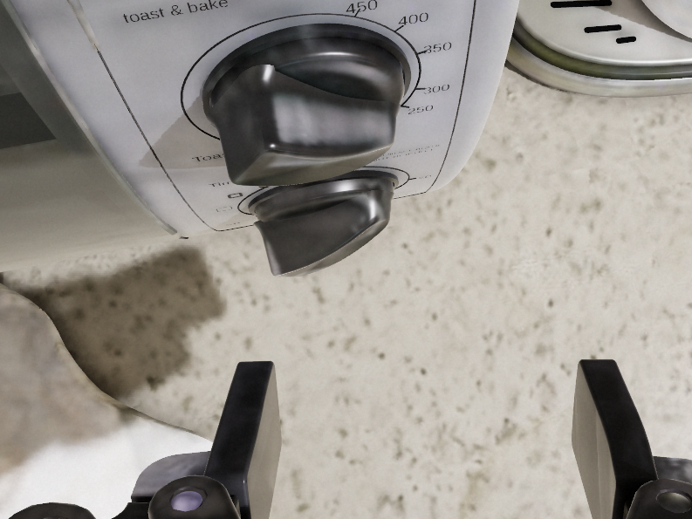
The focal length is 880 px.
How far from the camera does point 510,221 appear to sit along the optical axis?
11.84 inches

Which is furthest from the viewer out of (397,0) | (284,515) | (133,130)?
(284,515)

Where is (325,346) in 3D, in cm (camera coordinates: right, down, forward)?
(-0.7, 3.0, 29.6)

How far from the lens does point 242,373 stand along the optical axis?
0.169 metres

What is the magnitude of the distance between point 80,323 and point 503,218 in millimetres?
147

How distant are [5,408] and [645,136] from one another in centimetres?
22.6

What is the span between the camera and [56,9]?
13.5cm

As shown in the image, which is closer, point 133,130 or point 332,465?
point 133,130

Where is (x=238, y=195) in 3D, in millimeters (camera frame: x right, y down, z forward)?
(-25, -15, 211)

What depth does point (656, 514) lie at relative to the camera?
0.126 metres

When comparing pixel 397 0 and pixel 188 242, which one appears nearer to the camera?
pixel 397 0

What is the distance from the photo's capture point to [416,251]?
0.300 metres

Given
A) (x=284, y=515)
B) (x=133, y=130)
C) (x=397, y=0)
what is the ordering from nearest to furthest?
(x=397, y=0)
(x=133, y=130)
(x=284, y=515)

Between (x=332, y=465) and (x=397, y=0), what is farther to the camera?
(x=332, y=465)

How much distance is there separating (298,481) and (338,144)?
16.7cm

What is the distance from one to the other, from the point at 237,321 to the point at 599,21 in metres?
0.156

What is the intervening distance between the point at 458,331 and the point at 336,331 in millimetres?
42

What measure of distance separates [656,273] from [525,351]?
54 millimetres

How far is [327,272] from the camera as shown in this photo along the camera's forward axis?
0.299 metres

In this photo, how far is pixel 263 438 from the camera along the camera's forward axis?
0.520 ft

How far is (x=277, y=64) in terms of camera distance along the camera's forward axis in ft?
0.485

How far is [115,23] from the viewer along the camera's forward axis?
0.457 feet

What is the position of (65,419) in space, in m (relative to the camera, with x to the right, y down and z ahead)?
(-0.085, 0.049, 0.270)
